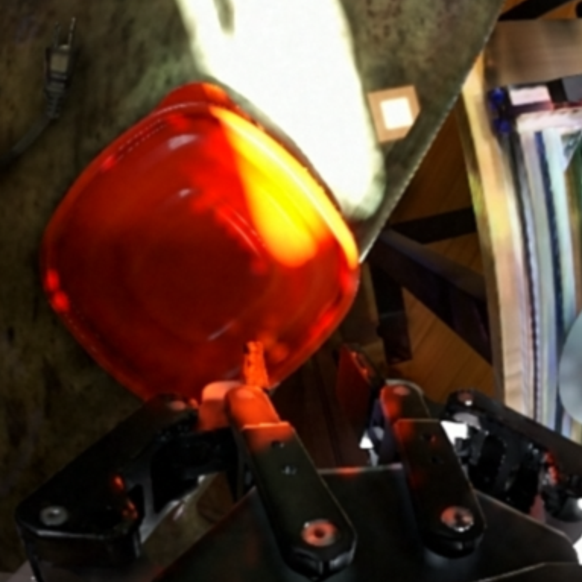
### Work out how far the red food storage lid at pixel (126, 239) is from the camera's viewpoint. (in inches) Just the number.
9.3

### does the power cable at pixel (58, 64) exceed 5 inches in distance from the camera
Yes

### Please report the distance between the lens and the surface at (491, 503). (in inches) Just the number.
3.3

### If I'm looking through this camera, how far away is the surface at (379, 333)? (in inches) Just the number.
47.1

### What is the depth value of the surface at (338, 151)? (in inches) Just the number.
9.4

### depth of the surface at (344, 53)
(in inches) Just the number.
8.9

